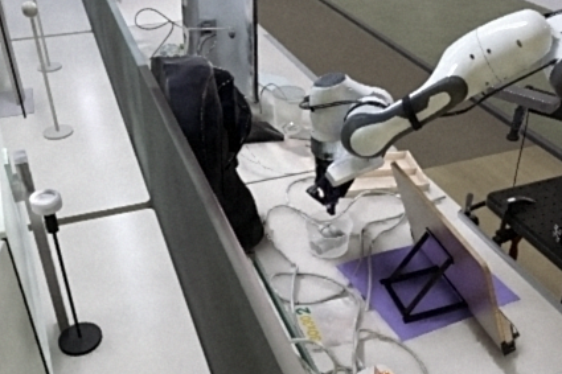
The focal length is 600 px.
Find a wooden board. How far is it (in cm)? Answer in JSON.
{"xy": [429, 226], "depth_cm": 131.0}
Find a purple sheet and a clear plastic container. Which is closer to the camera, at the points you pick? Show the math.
Purple sheet: pixel (384, 307), depth ≈ 132.8 cm
Clear plastic container: pixel (282, 111), depth ≈ 197.1 cm
Depths: 132.8 < 197.1
Closer: purple sheet
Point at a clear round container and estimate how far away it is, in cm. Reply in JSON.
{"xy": [315, 238], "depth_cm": 144.7}
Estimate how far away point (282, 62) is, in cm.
258.0
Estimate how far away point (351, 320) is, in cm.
129.9
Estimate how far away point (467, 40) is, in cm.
112.9
